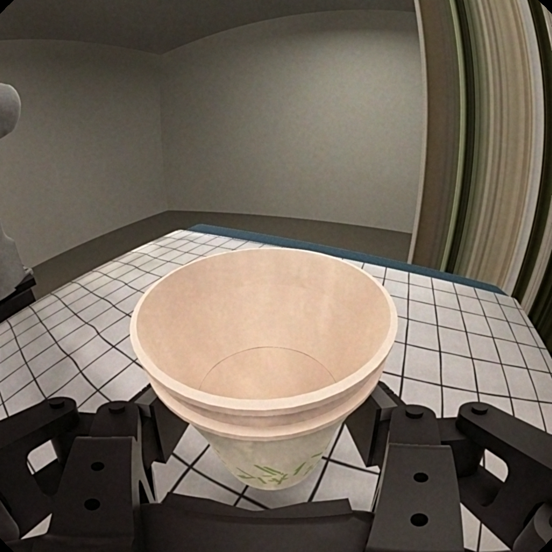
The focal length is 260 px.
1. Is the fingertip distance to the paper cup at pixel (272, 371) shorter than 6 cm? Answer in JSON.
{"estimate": true}
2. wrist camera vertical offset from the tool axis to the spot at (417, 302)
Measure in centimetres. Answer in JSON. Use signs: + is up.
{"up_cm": 1.2}
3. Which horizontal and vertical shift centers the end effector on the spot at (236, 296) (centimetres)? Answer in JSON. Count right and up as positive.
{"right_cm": -1.3, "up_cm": 3.8}
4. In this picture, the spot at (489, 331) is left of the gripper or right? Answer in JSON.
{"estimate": "right"}
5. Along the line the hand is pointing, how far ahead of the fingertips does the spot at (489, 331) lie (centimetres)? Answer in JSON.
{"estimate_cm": 13.6}
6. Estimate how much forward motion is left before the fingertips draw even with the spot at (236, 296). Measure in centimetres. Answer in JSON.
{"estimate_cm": 1.0}
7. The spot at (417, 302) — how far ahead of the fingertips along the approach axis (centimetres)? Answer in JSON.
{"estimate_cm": 20.2}
